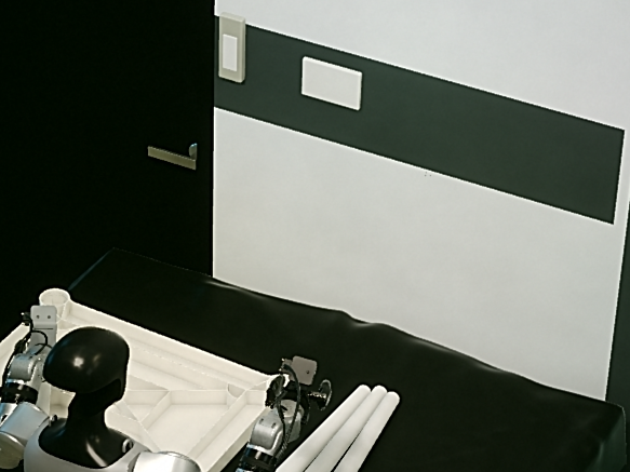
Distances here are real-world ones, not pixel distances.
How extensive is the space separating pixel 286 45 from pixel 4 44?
796 millimetres

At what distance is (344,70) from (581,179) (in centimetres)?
49.2

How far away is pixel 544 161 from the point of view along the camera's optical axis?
444.9 cm

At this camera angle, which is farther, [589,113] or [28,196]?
[28,196]

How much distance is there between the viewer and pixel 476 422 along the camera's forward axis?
4514 mm

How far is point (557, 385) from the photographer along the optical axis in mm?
4718

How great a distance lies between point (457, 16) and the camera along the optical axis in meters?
4.366

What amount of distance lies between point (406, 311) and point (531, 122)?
0.561 metres

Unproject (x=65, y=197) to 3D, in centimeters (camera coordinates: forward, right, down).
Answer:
(525.2, -54.2, -8.5)

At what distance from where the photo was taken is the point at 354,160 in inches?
183.02

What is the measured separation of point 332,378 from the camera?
460.8 cm

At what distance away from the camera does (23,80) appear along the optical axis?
5127 mm

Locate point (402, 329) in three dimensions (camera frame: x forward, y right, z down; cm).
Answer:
(482.3, 17.5, 18.8)

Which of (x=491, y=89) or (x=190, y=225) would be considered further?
(x=190, y=225)

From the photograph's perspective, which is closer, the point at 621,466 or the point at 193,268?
the point at 621,466

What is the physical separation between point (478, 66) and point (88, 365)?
1040 mm

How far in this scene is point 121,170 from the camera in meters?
5.135

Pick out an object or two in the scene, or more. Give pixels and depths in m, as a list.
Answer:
- white table leg (377, 394): 4.534 m
